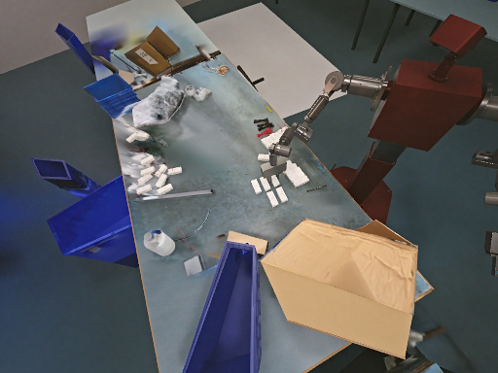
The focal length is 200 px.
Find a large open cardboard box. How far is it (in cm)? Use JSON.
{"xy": [358, 273], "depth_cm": 72.0}
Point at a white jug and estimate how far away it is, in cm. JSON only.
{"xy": [162, 249], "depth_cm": 107.5}
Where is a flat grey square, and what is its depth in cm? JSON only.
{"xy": [192, 266], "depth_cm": 111.1}
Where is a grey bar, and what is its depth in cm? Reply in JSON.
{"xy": [150, 197], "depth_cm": 135.4}
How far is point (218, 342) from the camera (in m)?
0.923
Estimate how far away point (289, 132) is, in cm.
107.2
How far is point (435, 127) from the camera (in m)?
0.834
